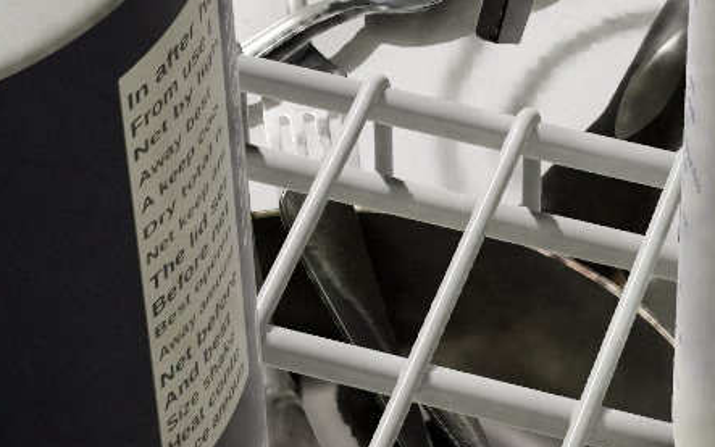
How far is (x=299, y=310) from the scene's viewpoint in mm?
881

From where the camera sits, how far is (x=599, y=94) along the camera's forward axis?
0.952m

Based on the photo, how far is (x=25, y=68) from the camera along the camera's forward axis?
329 millimetres

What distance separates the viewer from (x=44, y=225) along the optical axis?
34.6 centimetres

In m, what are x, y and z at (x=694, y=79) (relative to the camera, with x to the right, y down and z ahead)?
(0.041, -0.017, 0.401)

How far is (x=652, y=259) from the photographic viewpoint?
1.612ft

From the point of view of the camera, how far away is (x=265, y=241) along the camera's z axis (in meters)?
0.875

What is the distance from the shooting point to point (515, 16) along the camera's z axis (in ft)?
2.835

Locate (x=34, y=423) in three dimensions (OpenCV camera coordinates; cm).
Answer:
(-3.5, 2.2, 36.6)

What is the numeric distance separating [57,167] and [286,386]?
1.632 ft

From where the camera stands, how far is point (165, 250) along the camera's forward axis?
36.5 centimetres

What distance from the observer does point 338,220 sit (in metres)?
0.866

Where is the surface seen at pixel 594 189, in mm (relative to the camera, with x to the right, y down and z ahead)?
(62, -9, 872)
